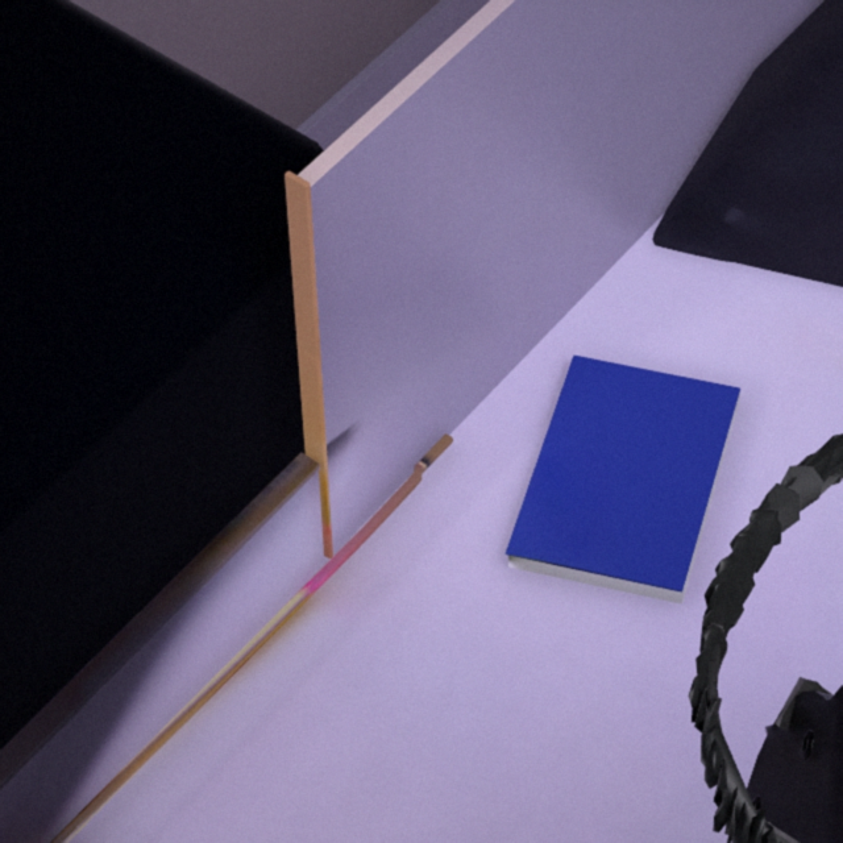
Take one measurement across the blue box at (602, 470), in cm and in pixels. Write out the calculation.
True size ≈ 6.3 cm
Edges: (540, 453), (711, 501)
Size in the image = sqrt((711 - 540)^2 + (501 - 453)^2) = 178 px
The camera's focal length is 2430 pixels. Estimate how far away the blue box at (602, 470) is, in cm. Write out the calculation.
Depth = focal length * true size / size in the image = 2430 * 6.3 / 178 = 86.0 cm
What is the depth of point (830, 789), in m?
0.42
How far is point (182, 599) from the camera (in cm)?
76.3
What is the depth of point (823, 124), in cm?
97.3
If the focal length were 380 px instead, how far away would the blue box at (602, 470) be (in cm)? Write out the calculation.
Depth = focal length * true size / size in the image = 380 * 6.3 / 178 = 13.4 cm
